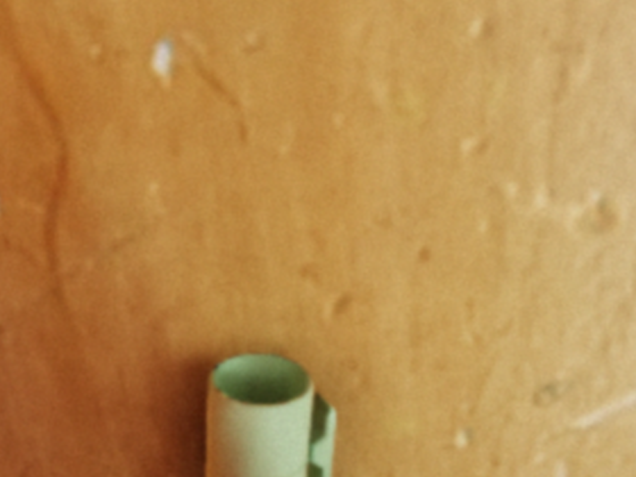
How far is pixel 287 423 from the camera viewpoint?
11.5 centimetres

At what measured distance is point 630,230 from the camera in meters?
0.12

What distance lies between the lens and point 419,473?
0.441ft

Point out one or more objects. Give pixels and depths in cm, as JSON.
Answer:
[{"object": "light green pen cap", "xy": [273, 391], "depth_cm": 12.6}]

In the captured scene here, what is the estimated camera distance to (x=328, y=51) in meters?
0.11

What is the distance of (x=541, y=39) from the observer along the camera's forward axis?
0.11m

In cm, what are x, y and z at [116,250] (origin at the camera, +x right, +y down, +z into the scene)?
(-2.5, 0.2, 11.7)

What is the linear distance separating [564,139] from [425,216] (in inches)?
0.69

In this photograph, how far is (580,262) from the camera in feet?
0.40

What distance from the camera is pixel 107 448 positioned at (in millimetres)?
129

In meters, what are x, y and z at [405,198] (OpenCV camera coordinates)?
(0.010, -0.004, 0.118)

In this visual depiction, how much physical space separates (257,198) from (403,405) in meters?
0.04

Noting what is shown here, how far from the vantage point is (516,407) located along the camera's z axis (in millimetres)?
131

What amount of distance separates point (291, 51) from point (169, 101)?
0.01 meters
